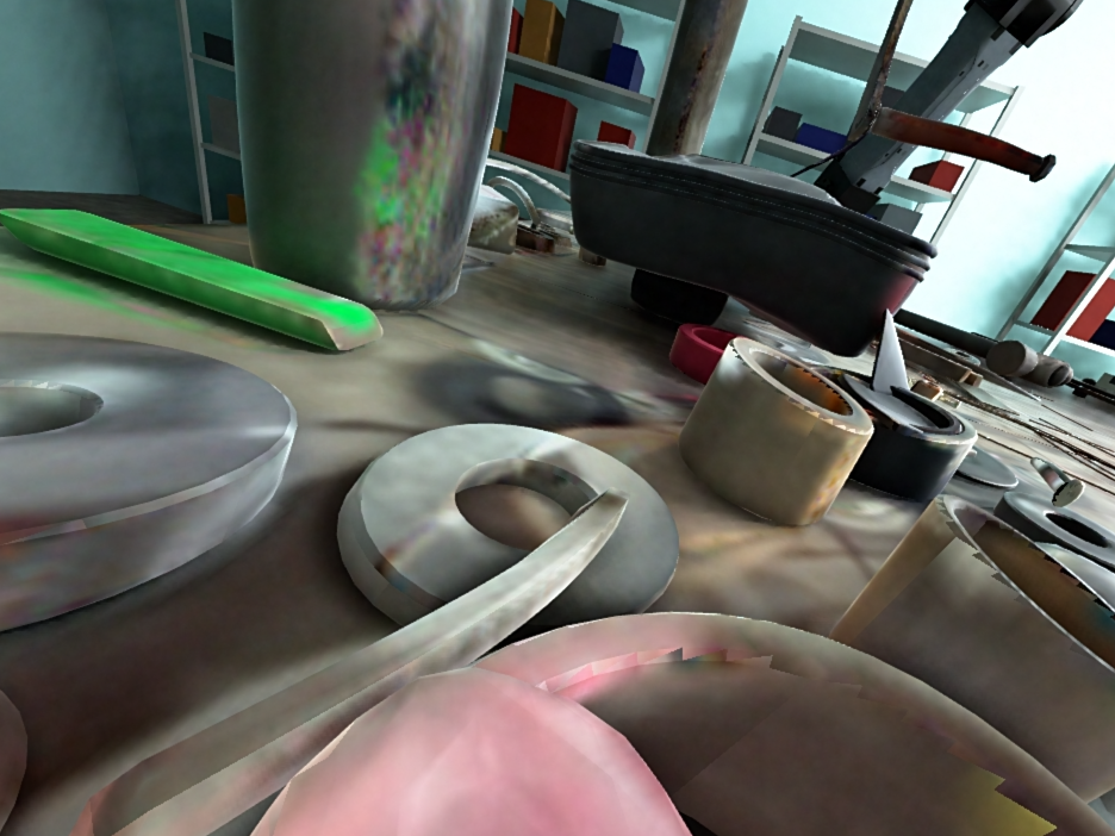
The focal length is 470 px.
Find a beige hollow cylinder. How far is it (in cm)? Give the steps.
Pixel: (758, 410)
Edge pixels: (700, 396), (848, 477)
Apparent size = sqrt((848 - 700)^2 + (477 - 396)^2) = 169 px
True size: about 3.3 cm
Distance = focal length * true size / apparent size = 470 * 3.3 / 169 = 9.2 cm
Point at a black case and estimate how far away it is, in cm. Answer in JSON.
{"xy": [815, 253], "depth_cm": 14.9}
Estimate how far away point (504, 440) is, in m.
0.079
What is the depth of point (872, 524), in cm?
10.2
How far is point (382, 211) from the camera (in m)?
0.115
